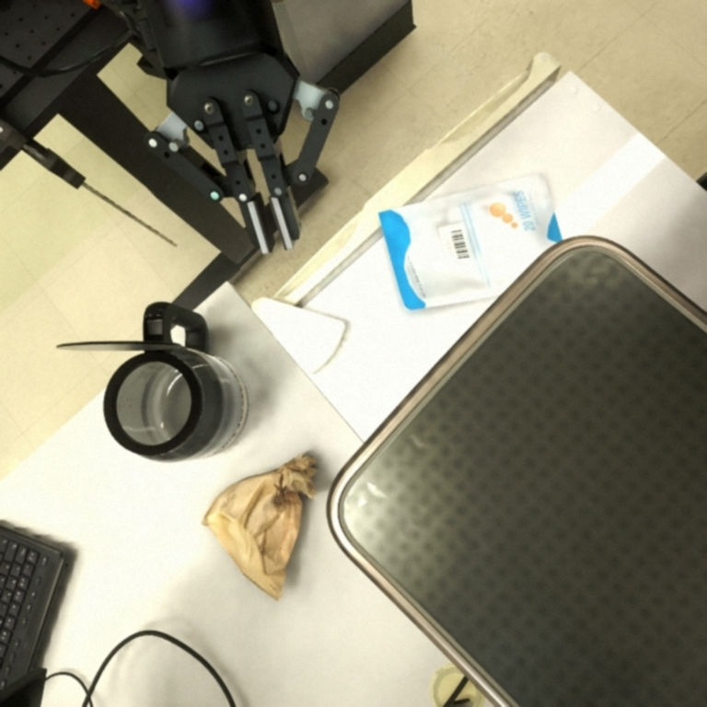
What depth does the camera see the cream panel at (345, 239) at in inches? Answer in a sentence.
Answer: The depth of the cream panel at (345, 239) is 26.7 inches.
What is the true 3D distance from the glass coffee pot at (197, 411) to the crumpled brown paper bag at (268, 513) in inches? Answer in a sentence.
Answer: The real-world distance between the glass coffee pot at (197, 411) and the crumpled brown paper bag at (268, 513) is approximately 6.7 inches.
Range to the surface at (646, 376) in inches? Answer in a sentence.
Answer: The surface at (646, 376) lies at roughly 9.6 inches from the camera.
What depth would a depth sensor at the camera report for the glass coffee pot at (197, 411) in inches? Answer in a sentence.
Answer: In camera coordinates, the glass coffee pot at (197, 411) has a depth of 24.6 inches.
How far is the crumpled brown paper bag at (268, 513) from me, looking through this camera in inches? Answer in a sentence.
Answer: The distance between the lens and the crumpled brown paper bag at (268, 513) is 27.2 inches.
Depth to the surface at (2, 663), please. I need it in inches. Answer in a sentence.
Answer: The surface at (2, 663) has a depth from the camera of 29.6 inches.
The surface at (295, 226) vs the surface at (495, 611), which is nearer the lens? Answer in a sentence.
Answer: The nearer to the camera, of the surface at (295, 226) and the surface at (495, 611), is the surface at (495, 611).
